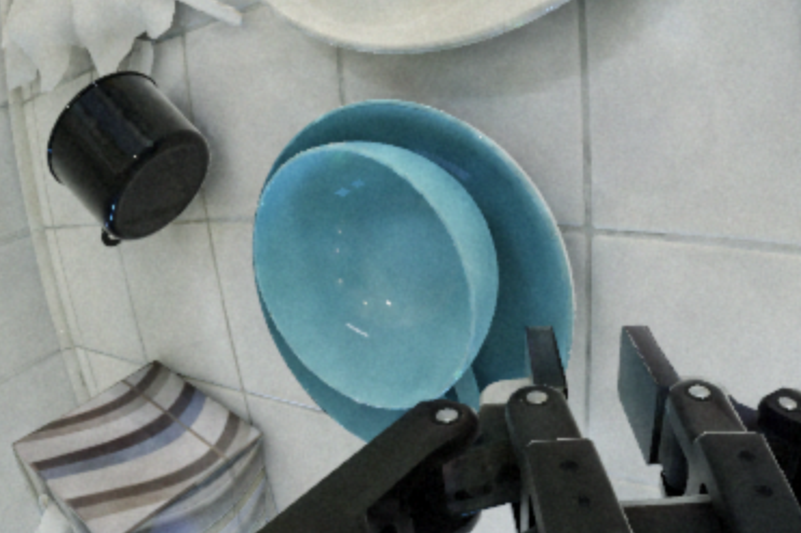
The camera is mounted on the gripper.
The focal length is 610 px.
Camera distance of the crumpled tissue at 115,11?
Approx. 267 mm
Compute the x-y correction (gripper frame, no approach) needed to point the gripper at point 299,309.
105 mm left / 17 mm down
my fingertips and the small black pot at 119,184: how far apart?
Approx. 229 mm
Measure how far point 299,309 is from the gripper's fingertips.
Approx. 136 mm
